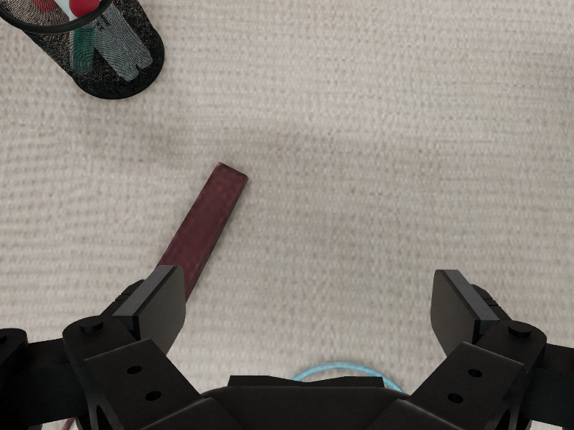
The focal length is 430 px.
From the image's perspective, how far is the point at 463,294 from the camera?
4.71 inches

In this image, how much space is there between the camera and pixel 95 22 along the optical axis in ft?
0.988

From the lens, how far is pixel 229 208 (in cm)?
35.2

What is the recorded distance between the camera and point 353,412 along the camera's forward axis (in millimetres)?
75

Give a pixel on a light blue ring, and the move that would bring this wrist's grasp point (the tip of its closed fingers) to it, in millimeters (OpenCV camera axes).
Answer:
(325,367), offset (22, 91, 172)

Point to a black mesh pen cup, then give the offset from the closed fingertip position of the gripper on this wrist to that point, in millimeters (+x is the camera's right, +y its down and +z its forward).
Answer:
(113, 89), offset (-159, -136, 237)

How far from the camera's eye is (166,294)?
131 mm

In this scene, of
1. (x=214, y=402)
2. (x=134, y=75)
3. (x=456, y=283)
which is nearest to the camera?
(x=214, y=402)

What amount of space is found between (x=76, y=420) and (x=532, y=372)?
0.342ft

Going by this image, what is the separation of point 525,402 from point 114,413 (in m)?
0.087

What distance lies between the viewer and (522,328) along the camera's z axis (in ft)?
0.317

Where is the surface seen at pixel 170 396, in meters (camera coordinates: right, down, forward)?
(-0.019, 0.030, 0.072)

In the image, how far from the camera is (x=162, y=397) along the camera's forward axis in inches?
2.82

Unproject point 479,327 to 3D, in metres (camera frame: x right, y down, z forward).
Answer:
(0.049, 0.029, 0.106)

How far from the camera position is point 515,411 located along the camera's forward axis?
0.080m

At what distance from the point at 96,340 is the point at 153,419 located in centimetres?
3.9

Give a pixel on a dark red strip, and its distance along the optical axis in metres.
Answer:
(197, 228), 0.349 metres

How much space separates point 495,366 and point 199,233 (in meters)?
0.292

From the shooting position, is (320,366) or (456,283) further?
(320,366)

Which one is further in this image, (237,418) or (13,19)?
(13,19)
